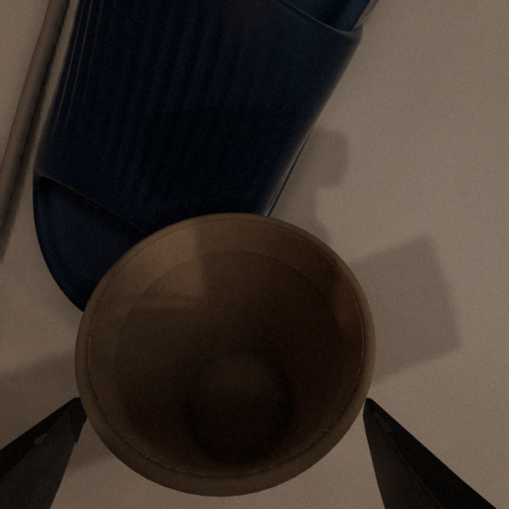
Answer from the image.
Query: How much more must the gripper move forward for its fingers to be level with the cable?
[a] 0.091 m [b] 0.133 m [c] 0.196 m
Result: a
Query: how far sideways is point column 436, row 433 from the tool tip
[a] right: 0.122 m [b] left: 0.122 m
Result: a
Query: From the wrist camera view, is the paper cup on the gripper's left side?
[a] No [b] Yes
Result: b
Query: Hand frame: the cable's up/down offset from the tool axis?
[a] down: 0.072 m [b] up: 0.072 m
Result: b
